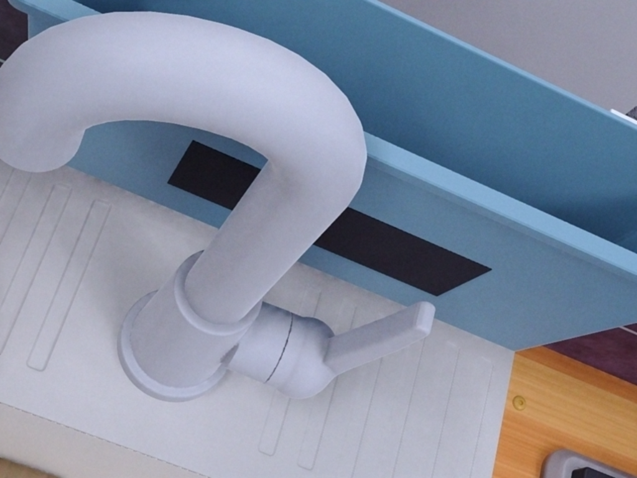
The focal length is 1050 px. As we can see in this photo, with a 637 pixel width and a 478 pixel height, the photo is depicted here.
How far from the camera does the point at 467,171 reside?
40.6 centimetres

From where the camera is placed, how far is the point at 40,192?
1.519ft

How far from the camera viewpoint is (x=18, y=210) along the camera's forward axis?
1.498ft

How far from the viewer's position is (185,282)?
0.391 m

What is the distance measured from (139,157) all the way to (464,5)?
2.580ft

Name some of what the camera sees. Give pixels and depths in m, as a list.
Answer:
- tap spout [134, 66]: 0.250 m
- tap lever [316, 358]: 0.416 m

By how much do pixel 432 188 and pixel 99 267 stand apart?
19.1cm

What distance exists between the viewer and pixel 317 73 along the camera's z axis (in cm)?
26.9

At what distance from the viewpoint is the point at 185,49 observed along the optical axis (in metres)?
0.250

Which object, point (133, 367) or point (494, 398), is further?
point (494, 398)

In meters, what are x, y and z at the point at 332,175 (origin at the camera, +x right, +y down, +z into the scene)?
(0.004, -0.017, 0.281)

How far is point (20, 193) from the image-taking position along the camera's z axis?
1.509 ft

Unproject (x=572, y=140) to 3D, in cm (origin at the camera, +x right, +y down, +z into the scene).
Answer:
(9.0, -3.5, 37.2)

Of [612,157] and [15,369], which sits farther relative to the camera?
[15,369]

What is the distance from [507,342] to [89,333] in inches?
7.05

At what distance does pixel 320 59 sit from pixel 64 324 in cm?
16.5

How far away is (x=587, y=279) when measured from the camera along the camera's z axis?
36.4 centimetres

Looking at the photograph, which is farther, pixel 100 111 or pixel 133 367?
pixel 133 367
